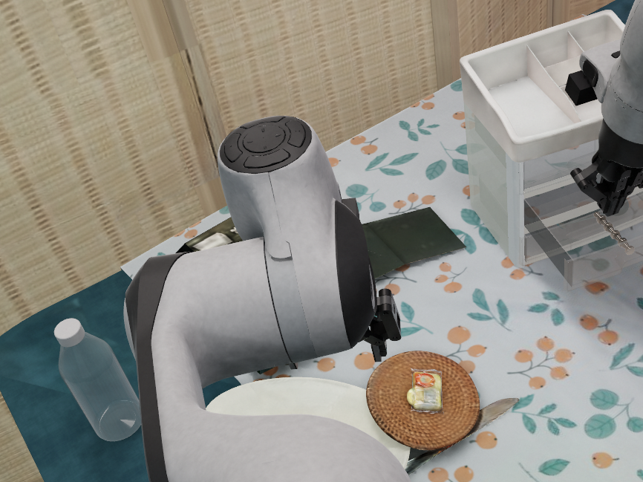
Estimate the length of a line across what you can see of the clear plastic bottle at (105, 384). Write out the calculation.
Physical size ≈ 6.2 cm
Edges: (76, 401), (125, 374)
Size in pixels = √((125 - 76)² + (401 - 374)²) = 56 px
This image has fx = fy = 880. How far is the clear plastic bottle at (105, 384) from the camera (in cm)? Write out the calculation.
Depth = focal length × physical size / size in pixels = 880 × 6.2 / 56 = 97.4 cm
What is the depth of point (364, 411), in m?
1.042
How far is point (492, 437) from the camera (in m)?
1.002
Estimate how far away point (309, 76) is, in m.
1.450
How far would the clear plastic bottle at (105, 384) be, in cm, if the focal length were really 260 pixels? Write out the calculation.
Depth = focal length × physical size / size in pixels = 260 × 6.2 / 56 = 28.8 cm
